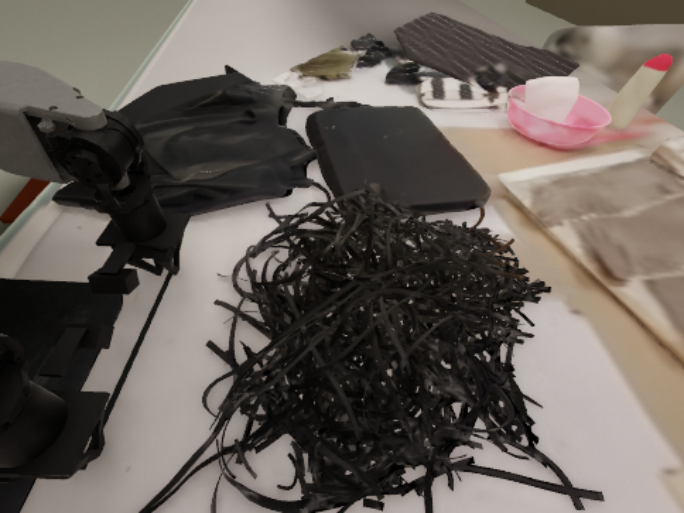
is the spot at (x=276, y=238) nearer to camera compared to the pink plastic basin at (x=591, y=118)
Yes
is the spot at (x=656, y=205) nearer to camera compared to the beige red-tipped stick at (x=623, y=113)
Yes
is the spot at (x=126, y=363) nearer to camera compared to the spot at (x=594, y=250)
Yes
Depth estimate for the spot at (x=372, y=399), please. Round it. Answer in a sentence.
Measured from the camera, the spot at (x=372, y=399) is 0.38 m away.
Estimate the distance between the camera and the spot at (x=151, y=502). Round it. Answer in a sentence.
The z-distance from the camera to the spot at (x=151, y=502) is 0.32 m.
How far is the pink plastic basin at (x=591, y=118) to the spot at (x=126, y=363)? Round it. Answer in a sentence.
Between the pink plastic basin at (x=591, y=118) and the spot at (x=126, y=363), the distance is 1.29 m.
